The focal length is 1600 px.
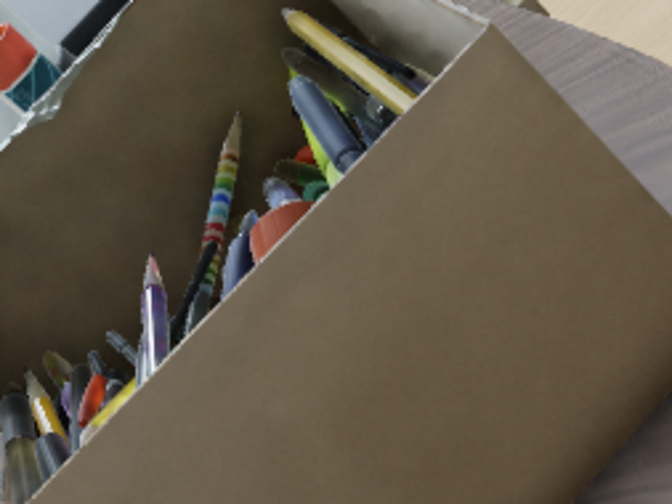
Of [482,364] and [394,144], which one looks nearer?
[394,144]

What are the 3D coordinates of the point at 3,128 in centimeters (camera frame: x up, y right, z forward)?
(7.9, -21.1, 103.0)

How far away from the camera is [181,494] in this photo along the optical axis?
14.41 inches

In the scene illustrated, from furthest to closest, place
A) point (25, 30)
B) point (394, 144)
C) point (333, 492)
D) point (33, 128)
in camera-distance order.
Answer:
point (25, 30), point (33, 128), point (333, 492), point (394, 144)

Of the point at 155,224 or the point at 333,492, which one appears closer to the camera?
the point at 333,492

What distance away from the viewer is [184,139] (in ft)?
1.902

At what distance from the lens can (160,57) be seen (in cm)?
56.8

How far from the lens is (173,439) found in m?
0.361

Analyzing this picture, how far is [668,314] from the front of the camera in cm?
39.3

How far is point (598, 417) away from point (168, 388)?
0.360 feet

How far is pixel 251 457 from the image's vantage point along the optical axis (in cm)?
36.8

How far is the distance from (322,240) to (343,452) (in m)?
0.053

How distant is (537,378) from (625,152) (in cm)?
12.5

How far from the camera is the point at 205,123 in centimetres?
58.0

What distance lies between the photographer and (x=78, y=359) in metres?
0.594

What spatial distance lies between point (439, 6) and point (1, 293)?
254mm

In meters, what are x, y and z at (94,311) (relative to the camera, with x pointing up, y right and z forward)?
(-0.021, -0.087, 0.590)

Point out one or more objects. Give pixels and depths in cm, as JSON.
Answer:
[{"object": "long yellow pencil", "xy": [296, 22], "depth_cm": 53.8}]
